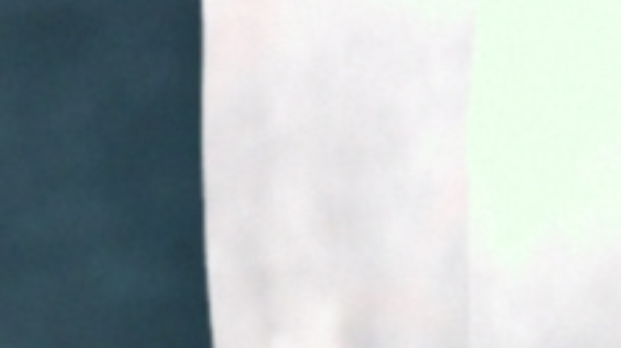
How far away does the point at (478, 27) sit from the point where this was shot? [centimetres] about 18.2 cm
Tell me how much more distant the point at (472, 242) is than the point at (226, 32). [centimetres] about 4.5 cm
Guess how far the point at (72, 64) is from the lens. [centimetres] about 18.8 cm
How far back from the lens is the point at (562, 45)? [centimetres] about 19.0 cm
For this image, determine the depth of the point at (619, 35). [centimetres] about 19.5 cm
